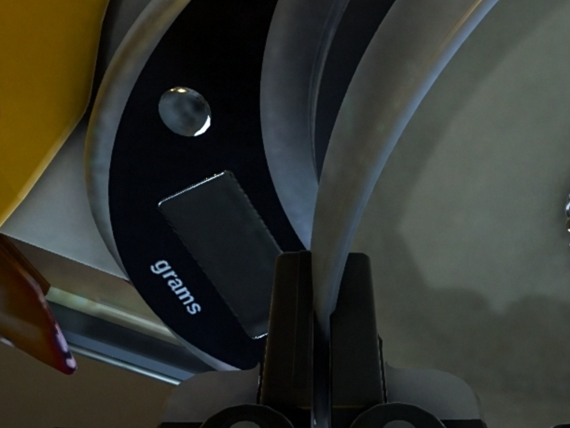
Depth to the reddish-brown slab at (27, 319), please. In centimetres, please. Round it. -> That's 83cm.
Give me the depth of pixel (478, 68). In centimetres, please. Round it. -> It's 15cm away.
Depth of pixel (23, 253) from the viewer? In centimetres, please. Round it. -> That's 92cm.
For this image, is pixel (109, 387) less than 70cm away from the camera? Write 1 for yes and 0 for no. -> 0
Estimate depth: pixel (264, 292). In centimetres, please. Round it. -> The depth is 21cm.
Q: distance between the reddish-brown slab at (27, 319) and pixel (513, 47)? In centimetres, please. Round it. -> 78cm or so.
